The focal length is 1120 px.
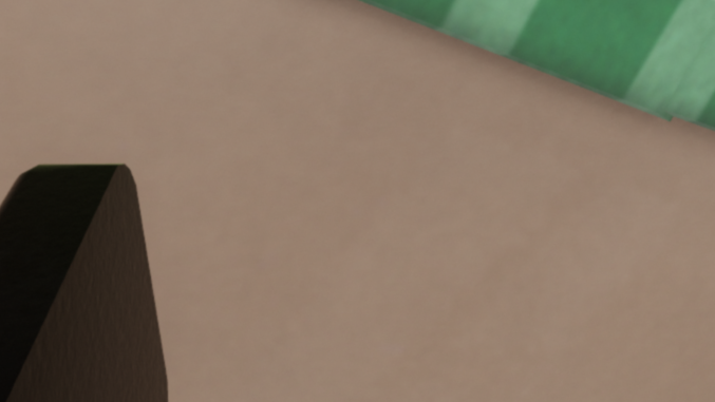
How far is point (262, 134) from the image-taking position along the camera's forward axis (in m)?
0.188

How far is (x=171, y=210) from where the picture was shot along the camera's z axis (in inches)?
7.51

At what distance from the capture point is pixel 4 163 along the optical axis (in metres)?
0.178

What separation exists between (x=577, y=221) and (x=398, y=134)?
4.5cm

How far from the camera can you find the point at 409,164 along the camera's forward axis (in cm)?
20.0

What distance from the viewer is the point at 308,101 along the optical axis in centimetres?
18.8

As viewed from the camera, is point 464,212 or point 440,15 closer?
point 440,15

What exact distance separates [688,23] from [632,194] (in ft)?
0.127

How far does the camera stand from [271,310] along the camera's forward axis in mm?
208

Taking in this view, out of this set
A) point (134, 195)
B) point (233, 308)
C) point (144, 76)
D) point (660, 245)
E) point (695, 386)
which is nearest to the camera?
point (134, 195)

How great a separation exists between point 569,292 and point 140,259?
168mm

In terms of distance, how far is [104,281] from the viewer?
0.063 meters

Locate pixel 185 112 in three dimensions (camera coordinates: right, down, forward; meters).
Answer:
(-0.028, -0.014, 0.182)

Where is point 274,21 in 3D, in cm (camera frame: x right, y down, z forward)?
(-1.3, -2.8, 17.8)

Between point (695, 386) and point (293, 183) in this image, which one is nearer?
point (293, 183)

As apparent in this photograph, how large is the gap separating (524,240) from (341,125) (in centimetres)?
4.8

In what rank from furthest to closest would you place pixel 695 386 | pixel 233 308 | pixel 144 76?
pixel 695 386, pixel 233 308, pixel 144 76

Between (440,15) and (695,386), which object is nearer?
(440,15)

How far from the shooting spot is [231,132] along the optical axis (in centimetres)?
18.6

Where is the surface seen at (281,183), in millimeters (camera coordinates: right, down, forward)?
(-13, -3, 194)

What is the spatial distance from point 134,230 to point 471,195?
0.466 feet

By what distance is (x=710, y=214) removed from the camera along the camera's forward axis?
0.750ft

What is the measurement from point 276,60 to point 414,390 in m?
0.082
